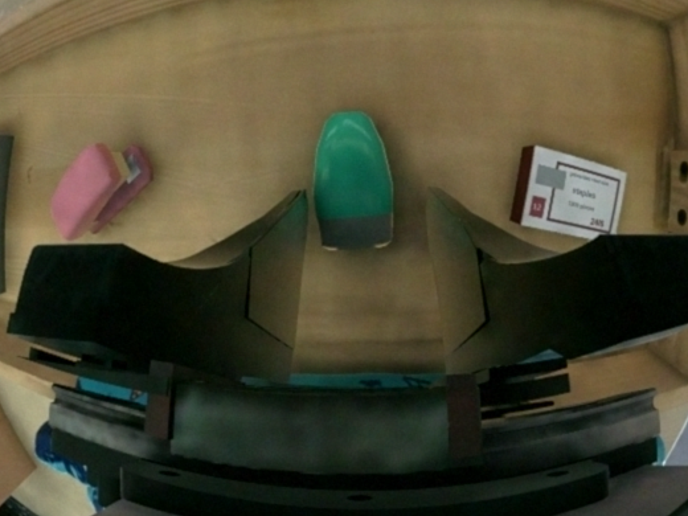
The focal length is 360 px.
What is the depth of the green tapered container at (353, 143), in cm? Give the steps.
True size ≈ 5.6 cm
Opposite edges: (352, 112), (352, 248)
Apparent size = 248 - 112 = 136 px
Distance = focal length · true size / apparent size = 360 · 5.6 / 136 = 14.8 cm
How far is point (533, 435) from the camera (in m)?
0.032
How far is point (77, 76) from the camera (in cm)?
16.2
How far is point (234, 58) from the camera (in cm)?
16.0
